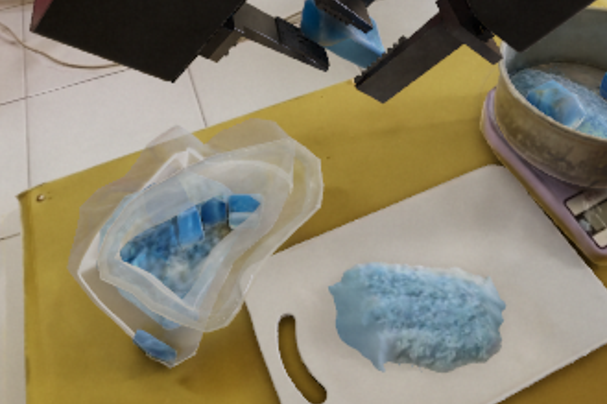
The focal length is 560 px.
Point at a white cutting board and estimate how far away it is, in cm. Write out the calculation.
Pixel: (471, 211)
Opposite edges: (274, 385), (566, 240)
Size in the image = sqrt((566 - 274)^2 + (385 - 240)^2) = 326 px
Actual size: about 30.1 cm
Distance = focal length * actual size / size in the image = 560 * 30.1 / 326 = 51.7 cm
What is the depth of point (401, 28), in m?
1.12
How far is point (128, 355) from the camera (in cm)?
50.0
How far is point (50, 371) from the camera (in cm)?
49.4
